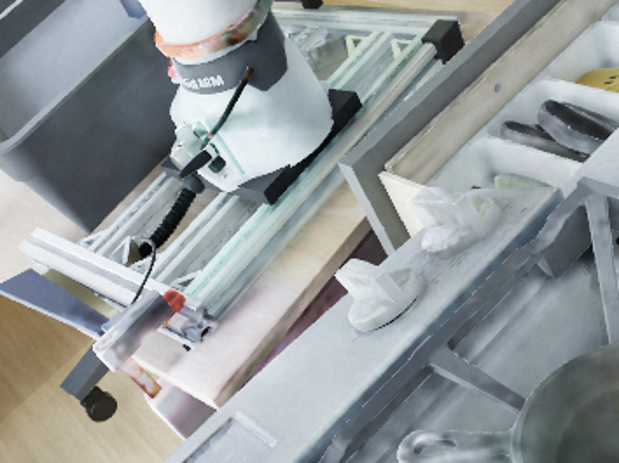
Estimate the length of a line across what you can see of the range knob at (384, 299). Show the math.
True size ≈ 3.7 cm
Endpoints: (373, 263), (392, 321)
Size in pixels = √((392 − 373)² + (321 − 263)²) = 61 px
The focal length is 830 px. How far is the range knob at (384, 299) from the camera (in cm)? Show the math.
Depth = focal length × true size / size in pixels = 830 × 3.7 / 61 = 50.3 cm
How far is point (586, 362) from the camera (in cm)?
37.7
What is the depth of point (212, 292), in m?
0.86
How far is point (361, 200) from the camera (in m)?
0.79
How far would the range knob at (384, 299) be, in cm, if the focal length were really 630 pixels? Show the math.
Depth = focal length × true size / size in pixels = 630 × 3.7 / 61 = 38.2 cm
